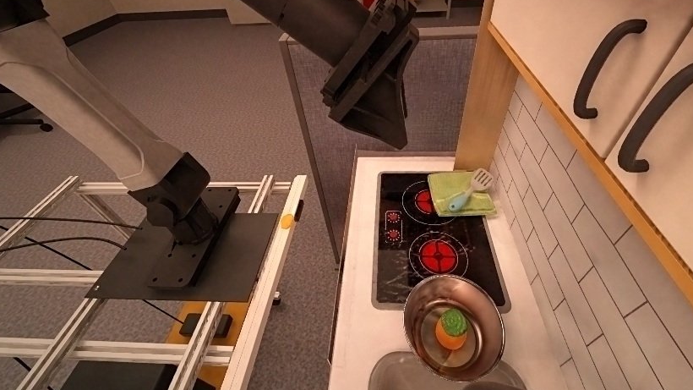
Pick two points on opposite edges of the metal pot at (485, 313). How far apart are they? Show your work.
Physical size ≈ 11.9 cm
Edge pixels: (420, 362), (487, 294)
Size in the image = √((487 - 420)² + (362 - 294)²) = 95 px
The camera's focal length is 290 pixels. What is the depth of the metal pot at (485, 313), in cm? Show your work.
Distance from the camera = focal length · physical size / size in the image = 290 · 11.9 / 95 = 36.3 cm
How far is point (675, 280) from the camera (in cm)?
14.3
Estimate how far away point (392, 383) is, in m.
0.379
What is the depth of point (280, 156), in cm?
167.5
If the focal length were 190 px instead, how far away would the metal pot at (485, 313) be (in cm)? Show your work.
Distance from the camera = focal length · physical size / size in the image = 190 · 11.9 / 95 = 23.8 cm
